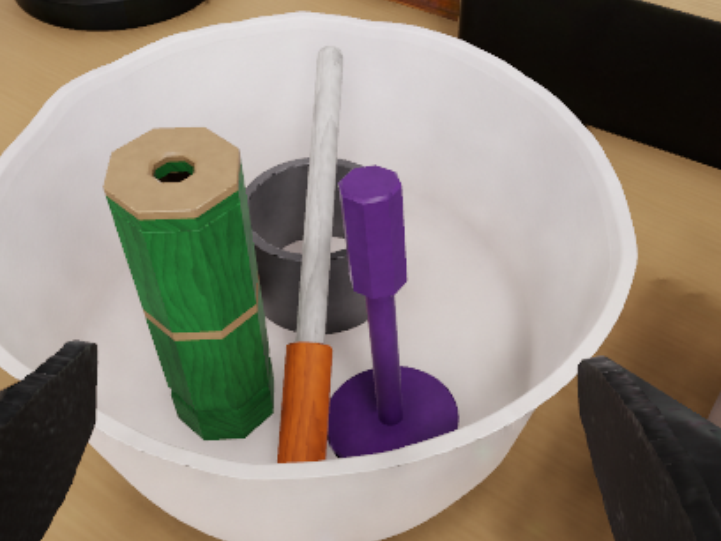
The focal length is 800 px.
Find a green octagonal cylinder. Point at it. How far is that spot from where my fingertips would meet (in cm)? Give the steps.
Where the fingertips would meet: at (341, 361), depth ≈ 11.6 cm
Green octagonal cylinder: at (188, 186), depth ≈ 23.0 cm
Ahead = object depth − fingertip depth = 23.0 − 11.6 = 11.4 cm
Right of the fingertips ≈ -5.0 cm
Down from the fingertips ≈ -4.1 cm
Total distance = √(ahead² + right² + down²) = √(11.4² + (-5.0)² + (-4.1)²) = 13.1 cm
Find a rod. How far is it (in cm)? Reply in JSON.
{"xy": [310, 366], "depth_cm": 29.2}
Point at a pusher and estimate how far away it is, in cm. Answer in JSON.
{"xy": [384, 395], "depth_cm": 29.9}
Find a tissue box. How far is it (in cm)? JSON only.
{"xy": [644, 82], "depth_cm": 42.7}
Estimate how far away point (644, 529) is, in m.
0.08
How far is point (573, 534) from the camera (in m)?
0.30
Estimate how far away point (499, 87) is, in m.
0.34
